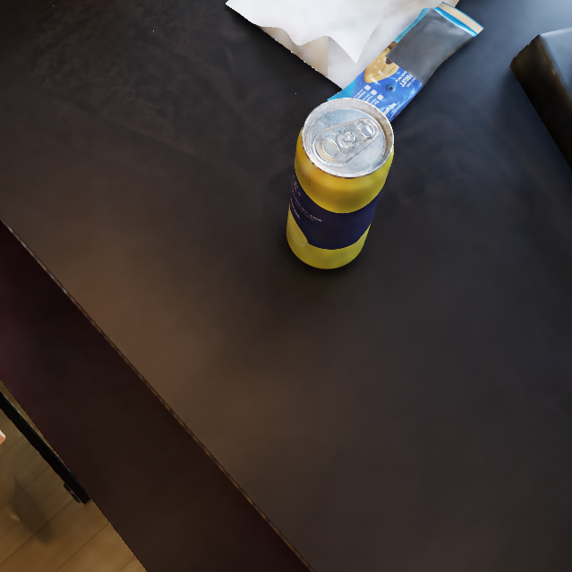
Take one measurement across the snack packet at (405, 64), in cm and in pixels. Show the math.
Actual size: about 4.4 cm
Edges: (388, 45), (424, 84)
Size in pixels = sqrt((424 - 388)^2 + (84 - 45)^2) = 53 px
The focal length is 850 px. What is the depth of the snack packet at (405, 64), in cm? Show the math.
Depth = focal length * actual size / size in pixels = 850 * 4.4 / 53 = 70.6 cm
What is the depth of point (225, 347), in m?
0.608
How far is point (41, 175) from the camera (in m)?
0.669
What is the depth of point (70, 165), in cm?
67.1
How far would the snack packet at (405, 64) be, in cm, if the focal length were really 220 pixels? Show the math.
Depth = focal length * actual size / size in pixels = 220 * 4.4 / 53 = 18.3 cm
